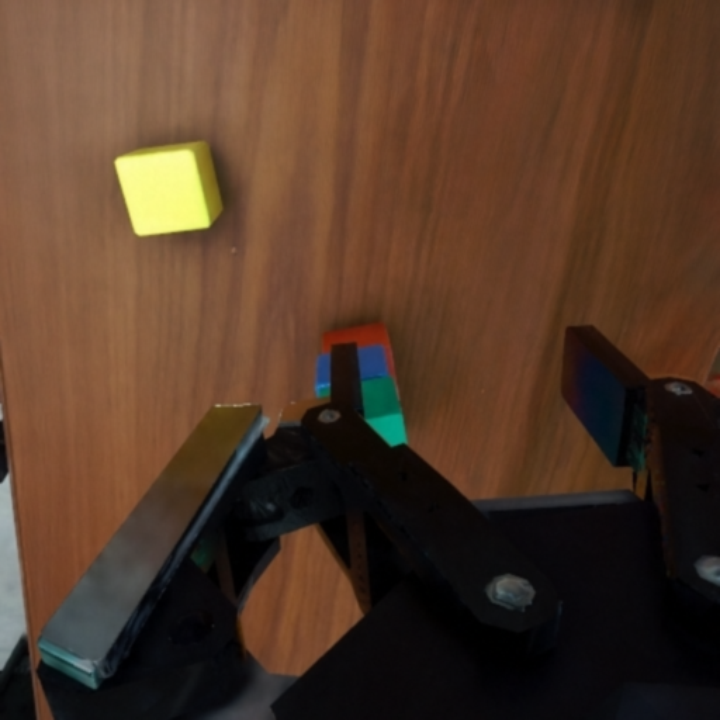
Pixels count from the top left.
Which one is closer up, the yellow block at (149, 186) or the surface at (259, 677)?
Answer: The surface at (259, 677)
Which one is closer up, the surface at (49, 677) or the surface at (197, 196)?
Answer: The surface at (49, 677)
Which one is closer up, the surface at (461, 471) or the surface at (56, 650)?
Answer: The surface at (56, 650)
